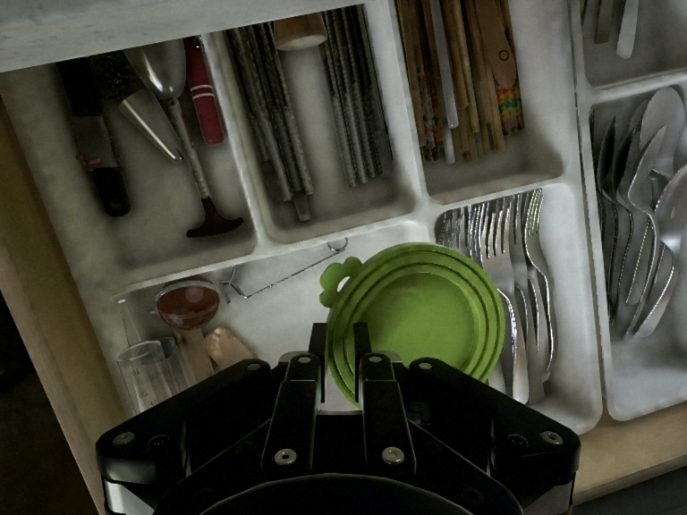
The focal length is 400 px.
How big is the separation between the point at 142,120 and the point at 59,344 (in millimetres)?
152

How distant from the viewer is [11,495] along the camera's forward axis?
543 mm

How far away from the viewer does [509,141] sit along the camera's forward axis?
336 millimetres

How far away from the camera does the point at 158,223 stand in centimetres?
30.3

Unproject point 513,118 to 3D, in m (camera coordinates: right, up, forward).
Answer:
(0.139, 0.114, 0.327)

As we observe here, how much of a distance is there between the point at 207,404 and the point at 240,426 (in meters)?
0.028

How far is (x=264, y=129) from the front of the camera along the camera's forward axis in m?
0.296

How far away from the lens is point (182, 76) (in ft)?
0.885

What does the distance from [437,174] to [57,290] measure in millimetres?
283

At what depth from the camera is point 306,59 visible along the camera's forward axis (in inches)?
11.75

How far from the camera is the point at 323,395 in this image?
6.42 inches

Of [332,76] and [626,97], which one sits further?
[626,97]

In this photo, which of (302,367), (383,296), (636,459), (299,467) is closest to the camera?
(299,467)

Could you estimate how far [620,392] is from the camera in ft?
1.221

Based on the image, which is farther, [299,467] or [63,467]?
[63,467]

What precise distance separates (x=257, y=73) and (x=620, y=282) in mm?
358

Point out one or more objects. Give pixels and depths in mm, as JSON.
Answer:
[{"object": "spoon", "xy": [674, 187], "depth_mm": 332}, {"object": "chopstick", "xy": [456, 82], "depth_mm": 308}, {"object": "metal utensil", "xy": [160, 60], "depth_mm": 255}, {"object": "clear plastic syringe", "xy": [156, 379], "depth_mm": 267}, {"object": "black-handled utensil", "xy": [99, 149], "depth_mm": 277}]

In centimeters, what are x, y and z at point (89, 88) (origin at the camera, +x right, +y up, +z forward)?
(-17.1, 11.3, 26.9)
